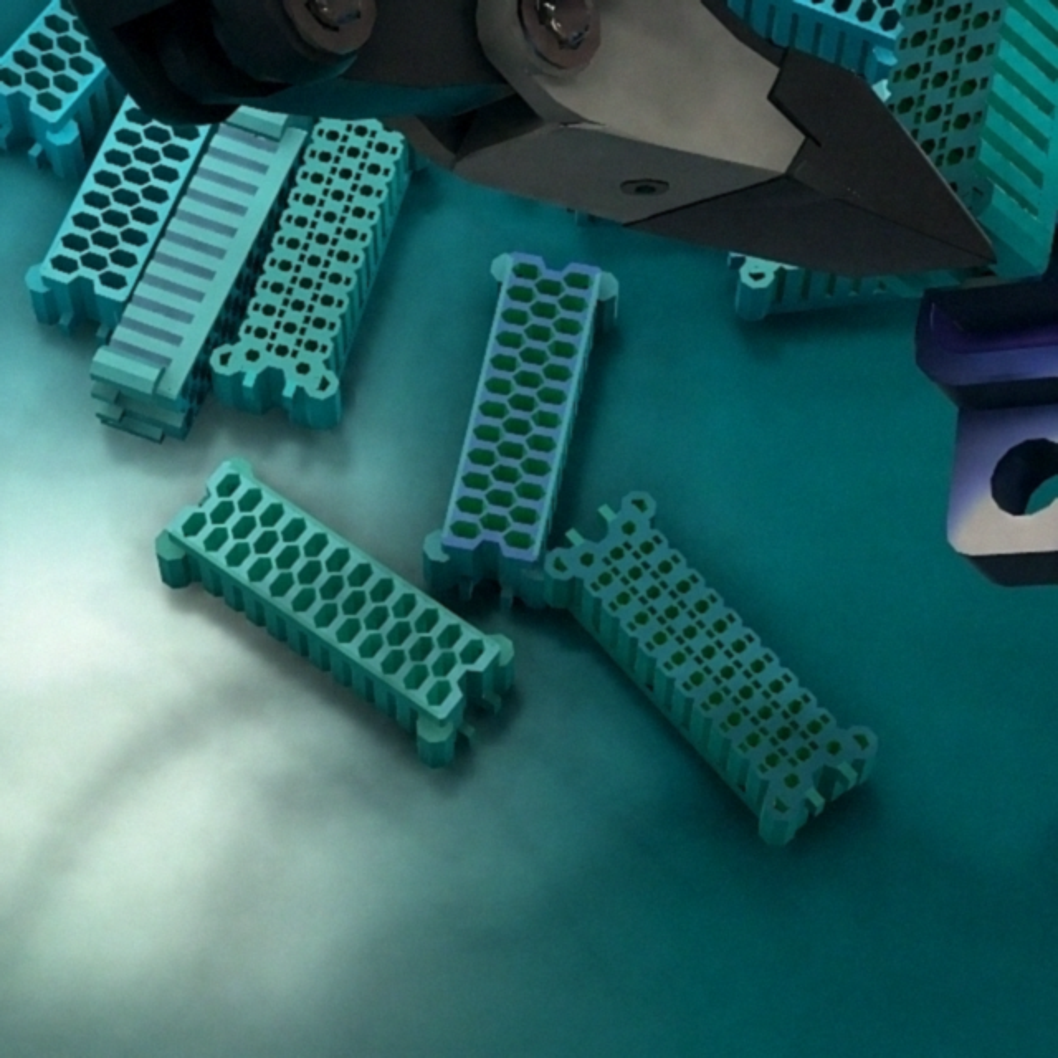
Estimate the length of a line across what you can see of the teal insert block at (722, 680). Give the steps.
True span ≈ 4.8 cm
Edge pixels: (596, 542), (832, 801)
Span in the image = √((832 - 596)² + (801 - 542)²) = 350 px
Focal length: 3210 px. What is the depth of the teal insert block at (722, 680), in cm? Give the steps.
Depth = focal length × true span / span in the image = 3210 × 4.8 / 350 = 44.0 cm
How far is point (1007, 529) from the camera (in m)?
0.315
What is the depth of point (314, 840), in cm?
43.8
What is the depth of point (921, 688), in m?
0.449
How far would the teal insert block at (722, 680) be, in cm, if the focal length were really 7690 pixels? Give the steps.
Depth = focal length × true span / span in the image = 7690 × 4.8 / 350 = 105.5 cm
